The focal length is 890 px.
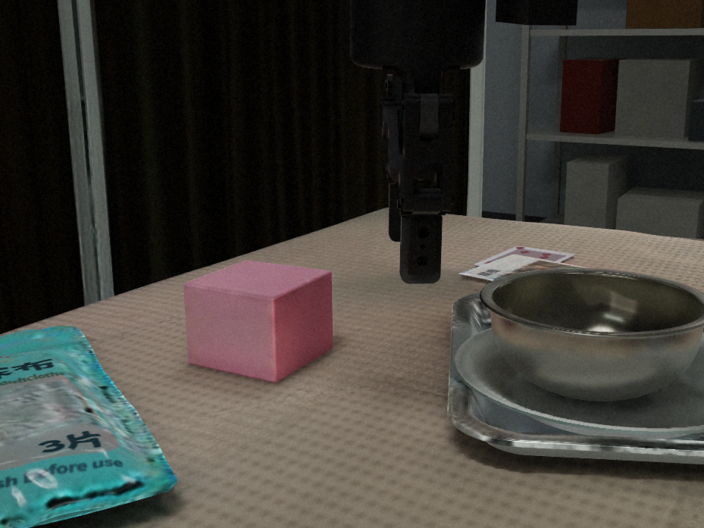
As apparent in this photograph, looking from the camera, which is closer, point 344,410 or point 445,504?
point 445,504

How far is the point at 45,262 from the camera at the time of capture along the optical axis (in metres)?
1.170

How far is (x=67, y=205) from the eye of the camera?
1234 mm

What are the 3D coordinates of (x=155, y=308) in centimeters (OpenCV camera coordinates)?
(-15.7, 3.6, 71.4)

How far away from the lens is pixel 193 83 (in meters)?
1.291

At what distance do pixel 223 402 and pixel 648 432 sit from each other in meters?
0.243

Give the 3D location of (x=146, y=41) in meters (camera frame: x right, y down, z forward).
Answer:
(-0.290, -0.314, 1.255)

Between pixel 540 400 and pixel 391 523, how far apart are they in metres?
0.155

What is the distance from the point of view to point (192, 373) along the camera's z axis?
0.579 meters

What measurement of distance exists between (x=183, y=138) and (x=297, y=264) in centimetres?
53.6

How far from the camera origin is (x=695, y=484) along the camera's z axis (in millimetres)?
429

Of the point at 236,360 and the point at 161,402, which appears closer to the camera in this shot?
the point at 161,402

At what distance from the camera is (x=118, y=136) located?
127.4 cm

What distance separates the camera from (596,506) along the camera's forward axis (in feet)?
1.348

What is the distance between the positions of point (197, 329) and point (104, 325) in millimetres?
128

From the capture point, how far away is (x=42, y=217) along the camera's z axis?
3.799 feet

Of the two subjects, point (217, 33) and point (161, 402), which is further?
point (217, 33)
